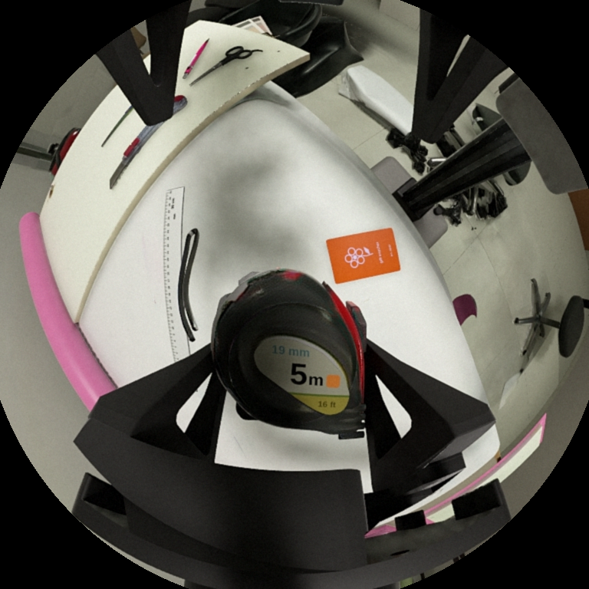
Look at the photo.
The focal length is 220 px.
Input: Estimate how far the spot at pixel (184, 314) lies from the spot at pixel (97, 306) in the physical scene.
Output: About 361 mm
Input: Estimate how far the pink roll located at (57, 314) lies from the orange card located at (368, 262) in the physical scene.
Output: About 600 mm
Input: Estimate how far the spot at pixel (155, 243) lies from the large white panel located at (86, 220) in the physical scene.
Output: About 202 mm
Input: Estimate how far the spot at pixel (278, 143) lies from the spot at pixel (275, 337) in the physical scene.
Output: About 268 mm
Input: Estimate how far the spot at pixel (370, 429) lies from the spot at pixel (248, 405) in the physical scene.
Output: About 57 mm
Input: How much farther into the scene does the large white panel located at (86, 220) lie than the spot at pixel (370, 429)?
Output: About 174 mm
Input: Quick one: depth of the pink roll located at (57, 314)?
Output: About 255 mm
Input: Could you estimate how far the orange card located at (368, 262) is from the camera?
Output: About 246 mm
